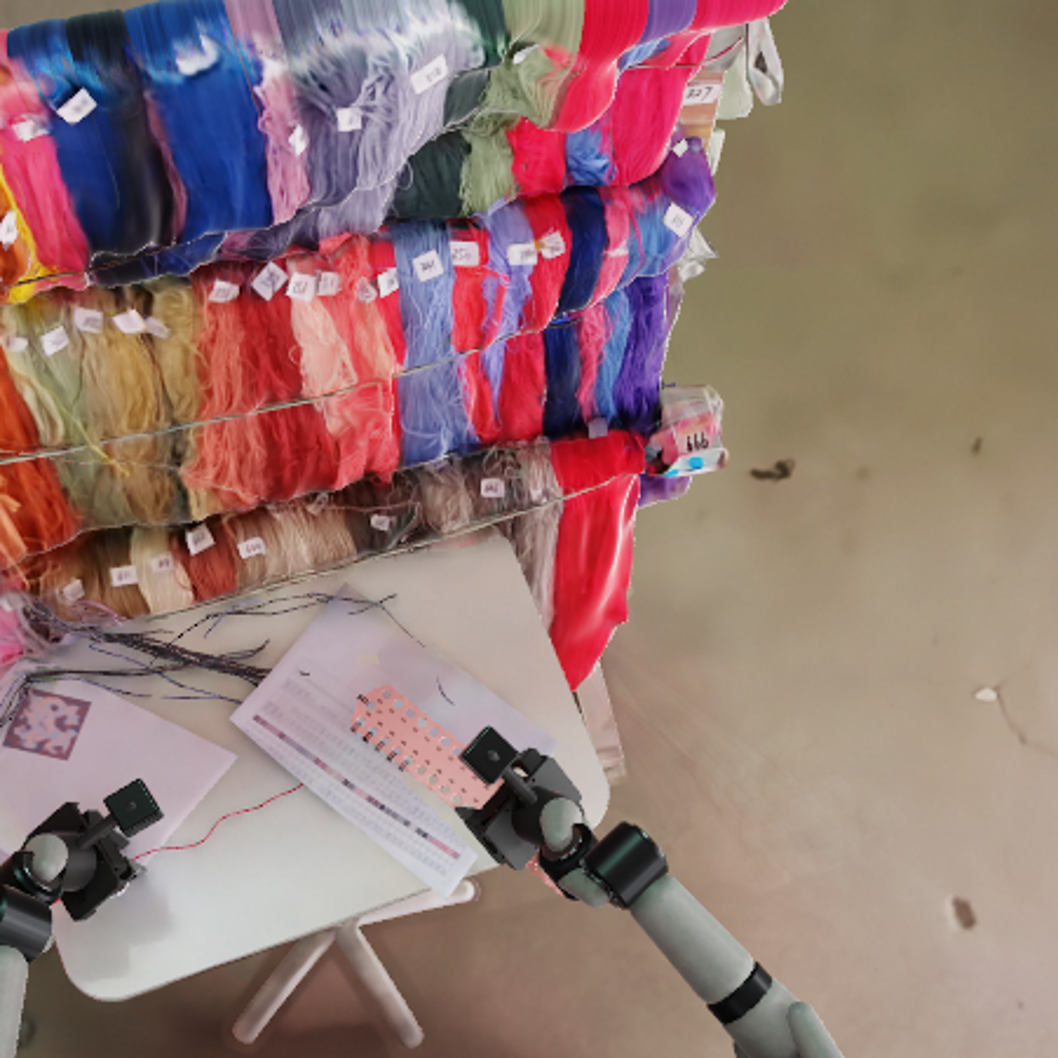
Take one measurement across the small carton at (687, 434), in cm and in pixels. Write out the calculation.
Actual size ≈ 9.6 cm
Edge pixels: (687, 385), (687, 475)
Size in pixels = 475 - 385 = 90 px
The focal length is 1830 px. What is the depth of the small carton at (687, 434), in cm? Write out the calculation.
Distance = focal length · actual size / size in pixels = 1830 · 9.6 / 90 = 195.2 cm
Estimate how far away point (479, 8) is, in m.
1.357
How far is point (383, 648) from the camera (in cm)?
197.0
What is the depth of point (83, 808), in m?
1.882
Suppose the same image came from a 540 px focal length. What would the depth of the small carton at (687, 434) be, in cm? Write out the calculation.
Distance = focal length · actual size / size in pixels = 540 · 9.6 / 90 = 57.6 cm
